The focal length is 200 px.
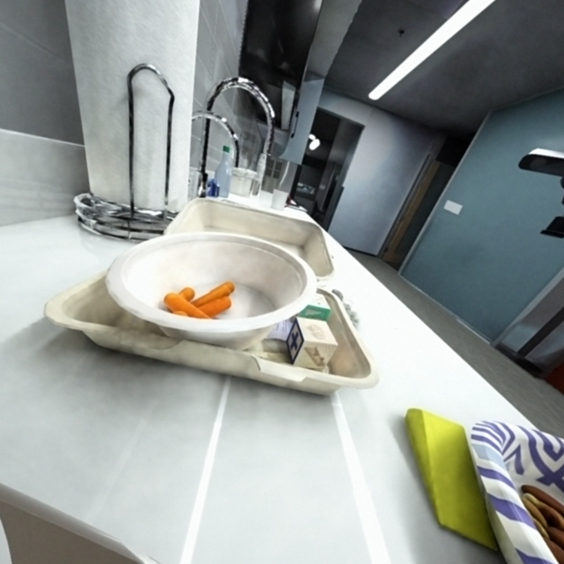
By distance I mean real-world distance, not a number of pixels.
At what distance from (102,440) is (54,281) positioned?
0.552 ft

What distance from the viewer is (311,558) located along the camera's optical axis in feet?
0.281

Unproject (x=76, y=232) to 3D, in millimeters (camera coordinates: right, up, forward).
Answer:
(-285, 68, 281)

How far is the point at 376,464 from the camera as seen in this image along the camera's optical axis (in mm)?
125

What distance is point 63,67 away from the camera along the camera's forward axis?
284mm

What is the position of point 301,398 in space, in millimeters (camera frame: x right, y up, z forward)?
(15, -87, 151)

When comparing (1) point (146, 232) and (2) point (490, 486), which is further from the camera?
(1) point (146, 232)

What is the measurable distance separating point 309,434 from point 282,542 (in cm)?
4.8

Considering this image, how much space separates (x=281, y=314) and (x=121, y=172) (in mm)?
323

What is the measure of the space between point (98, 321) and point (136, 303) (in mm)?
73

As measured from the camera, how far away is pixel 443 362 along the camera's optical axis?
0.248 m

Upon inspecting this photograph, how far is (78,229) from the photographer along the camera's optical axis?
29.0 centimetres

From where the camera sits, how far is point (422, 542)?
0.100 m

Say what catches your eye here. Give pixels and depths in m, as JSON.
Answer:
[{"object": "bottle", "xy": [223, 181], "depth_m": 1.004}, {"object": "yellow block", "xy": [458, 497], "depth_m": 0.116}, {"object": "metal holder", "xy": [86, 206], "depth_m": 0.281}]

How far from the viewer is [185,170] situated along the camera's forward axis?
0.342 m

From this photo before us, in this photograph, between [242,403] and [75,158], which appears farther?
[75,158]

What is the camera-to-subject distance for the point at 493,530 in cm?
10.9

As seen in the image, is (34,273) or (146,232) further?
(146,232)
